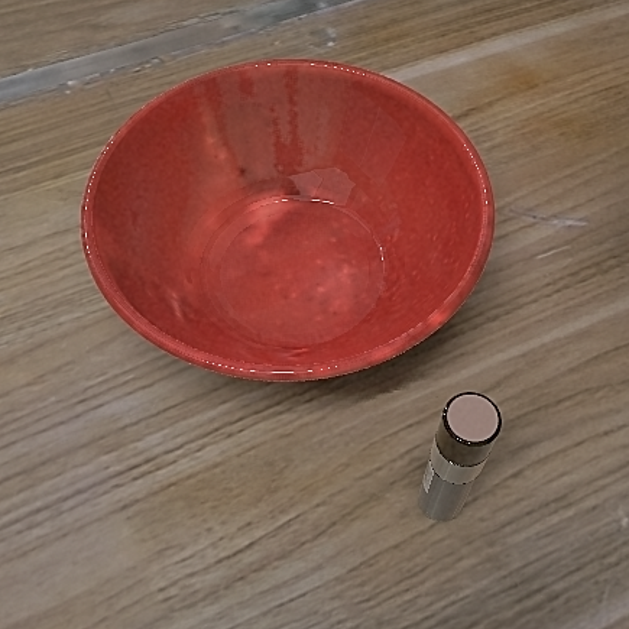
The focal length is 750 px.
need distance the lipstick at pixel [480, 415] to the red bowl at pixel [301, 198]
Report lengths in m. -> 0.173 meters
Which is farther out, pixel [253, 550] or the lipstick at pixel [480, 415]? -> Pixel [253, 550]
how far away is the red bowl at pixel [301, 198] from the camera in this shot
Report lengths in m. -> 0.362 meters
How far off is pixel [25, 294] from whoever took this picture (m)? -> 0.340 meters
i need the depth for pixel [378, 340]
Report lengths in m. -> 0.298 meters
please estimate depth for pixel [9, 363]
Report lengths in m. -> 0.322 meters
Let me check the distance from pixel [415, 61] to pixel [378, 340]. Report lengths in m. -> 0.200 meters
